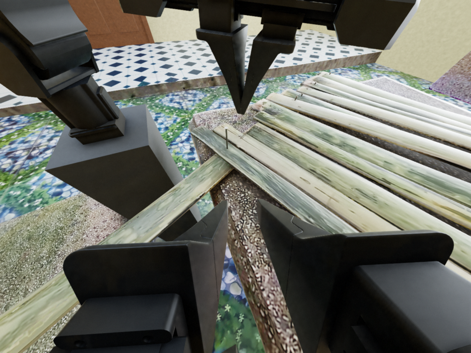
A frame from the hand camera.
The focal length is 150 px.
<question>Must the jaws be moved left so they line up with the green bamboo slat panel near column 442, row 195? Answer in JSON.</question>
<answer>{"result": false}</answer>
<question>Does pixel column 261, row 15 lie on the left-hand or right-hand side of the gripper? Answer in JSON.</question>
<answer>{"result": "right"}</answer>
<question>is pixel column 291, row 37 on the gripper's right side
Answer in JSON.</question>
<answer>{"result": true}</answer>
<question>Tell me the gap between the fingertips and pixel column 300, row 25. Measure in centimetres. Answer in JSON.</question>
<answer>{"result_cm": 13.6}</answer>
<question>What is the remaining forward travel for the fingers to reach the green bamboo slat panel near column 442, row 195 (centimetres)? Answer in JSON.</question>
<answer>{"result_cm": 3.5}</answer>
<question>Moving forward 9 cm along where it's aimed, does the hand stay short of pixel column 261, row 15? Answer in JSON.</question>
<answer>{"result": false}</answer>
